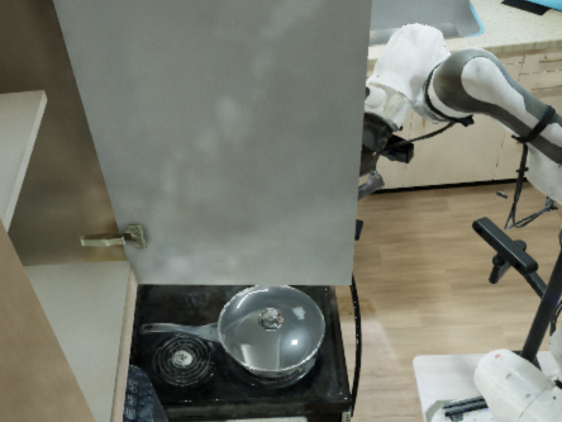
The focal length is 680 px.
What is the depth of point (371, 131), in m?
1.121
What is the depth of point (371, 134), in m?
1.120
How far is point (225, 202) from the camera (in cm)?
110.0
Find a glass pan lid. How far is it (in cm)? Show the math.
Position in the image: (296, 327)
Opposite edges: (217, 328), (325, 328)
Span in the image = 325 - 217 = 108 px
Physical span: about 27.1 cm
Distance from the camera = focal length * physical span / span in the image = 680 * 27.1 / 108 = 170.6 cm
